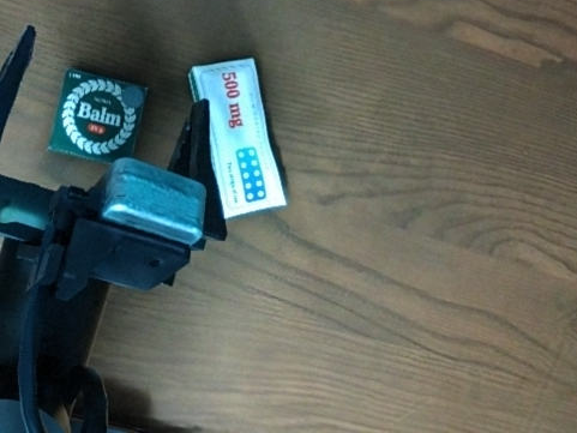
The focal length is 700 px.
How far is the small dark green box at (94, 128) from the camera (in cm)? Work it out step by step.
True size ≈ 6.4 cm
Edges: (87, 159), (106, 78)
Apparent size = √((106 - 87)² + (159 - 78)²) = 83 px
Depth = focal length × true size / apparent size = 700 × 6.4 / 83 = 54.0 cm
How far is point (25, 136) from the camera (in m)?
0.540
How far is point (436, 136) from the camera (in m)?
0.618
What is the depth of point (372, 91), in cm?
60.8
